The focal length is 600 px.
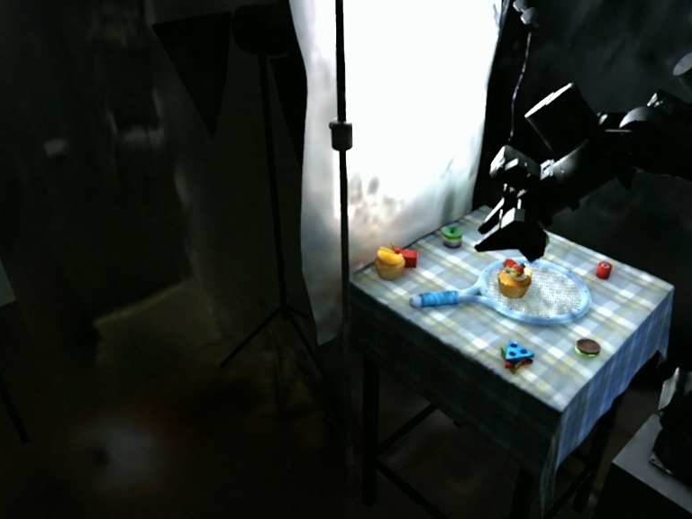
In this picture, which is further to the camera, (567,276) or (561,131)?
(567,276)

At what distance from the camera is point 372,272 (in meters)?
1.328

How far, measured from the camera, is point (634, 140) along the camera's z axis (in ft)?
2.191

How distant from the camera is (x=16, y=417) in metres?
1.880

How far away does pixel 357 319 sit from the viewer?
132.6 centimetres

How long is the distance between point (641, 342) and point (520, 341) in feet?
0.961

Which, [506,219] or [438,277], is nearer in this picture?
[506,219]

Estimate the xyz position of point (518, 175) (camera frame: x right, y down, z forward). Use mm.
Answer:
(215, -104, 738)

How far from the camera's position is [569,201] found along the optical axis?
75.5 centimetres

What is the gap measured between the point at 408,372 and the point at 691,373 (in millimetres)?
555

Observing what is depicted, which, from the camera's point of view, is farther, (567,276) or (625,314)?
(567,276)

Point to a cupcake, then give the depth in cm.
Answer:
(509, 277), 121.0 cm

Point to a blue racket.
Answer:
(468, 296)

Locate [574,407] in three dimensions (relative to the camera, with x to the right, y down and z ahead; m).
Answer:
(0.399, 0.258, 1.034)

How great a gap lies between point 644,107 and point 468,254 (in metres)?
0.704

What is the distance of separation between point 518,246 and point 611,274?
689 mm

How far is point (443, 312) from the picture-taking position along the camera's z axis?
47.53 inches

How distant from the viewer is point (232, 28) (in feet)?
5.215

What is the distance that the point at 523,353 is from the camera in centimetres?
107.2
